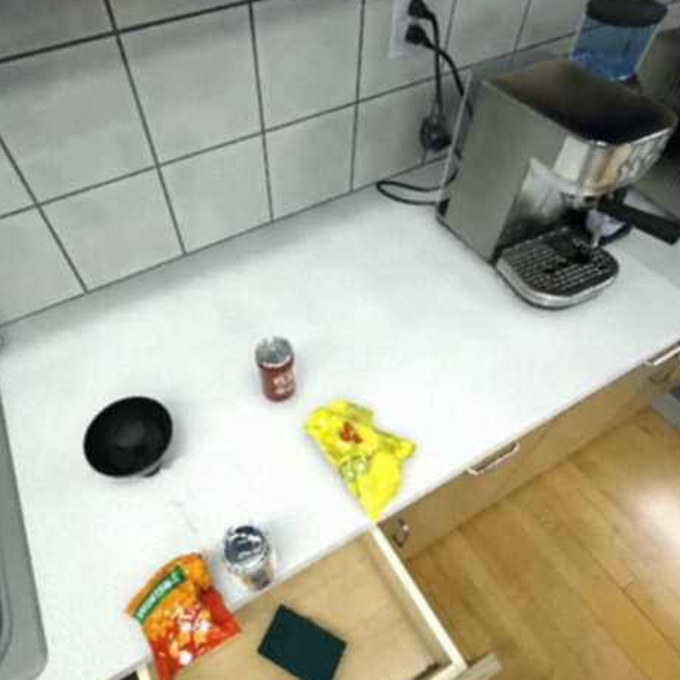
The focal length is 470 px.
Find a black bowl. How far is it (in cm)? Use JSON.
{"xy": [137, 429], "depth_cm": 71.2}
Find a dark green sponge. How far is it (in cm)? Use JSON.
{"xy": [322, 658], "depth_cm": 65.8}
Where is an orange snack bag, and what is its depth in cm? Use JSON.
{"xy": [174, 603], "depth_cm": 54.2}
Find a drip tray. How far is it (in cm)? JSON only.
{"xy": [548, 282], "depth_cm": 81.9}
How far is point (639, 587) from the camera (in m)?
1.329
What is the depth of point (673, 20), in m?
1.206
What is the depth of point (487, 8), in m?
0.912
